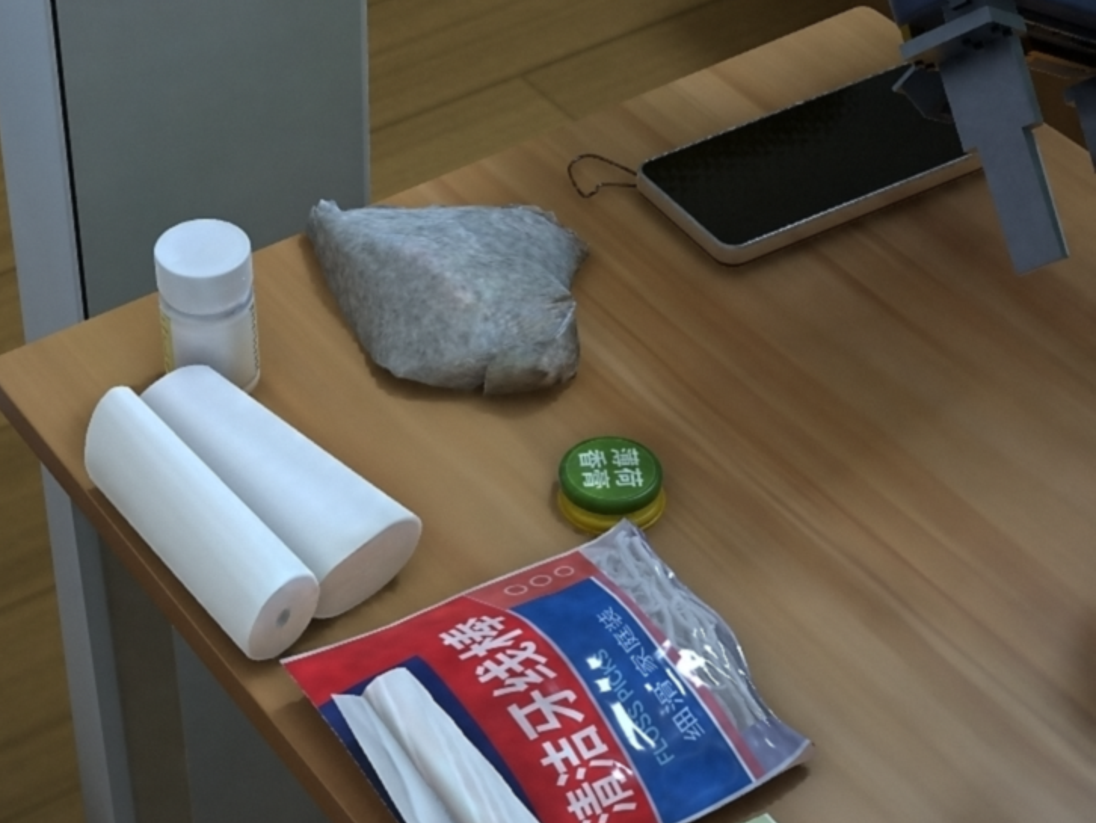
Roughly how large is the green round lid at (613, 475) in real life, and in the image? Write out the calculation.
Physical span ≈ 4.0 cm
Edge pixels: (558, 475), (662, 475)
Span in pixels = 662 − 558 = 104 px
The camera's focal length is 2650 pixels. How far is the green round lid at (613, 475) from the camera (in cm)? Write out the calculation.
Distance = focal length × physical span / span in pixels = 2650 × 4.0 / 104 = 101.9 cm
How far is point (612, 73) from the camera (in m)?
2.573
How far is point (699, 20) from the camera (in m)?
2.640
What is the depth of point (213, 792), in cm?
162.1
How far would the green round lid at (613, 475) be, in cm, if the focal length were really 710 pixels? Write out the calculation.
Distance = focal length × physical span / span in pixels = 710 × 4.0 / 104 = 27.3 cm
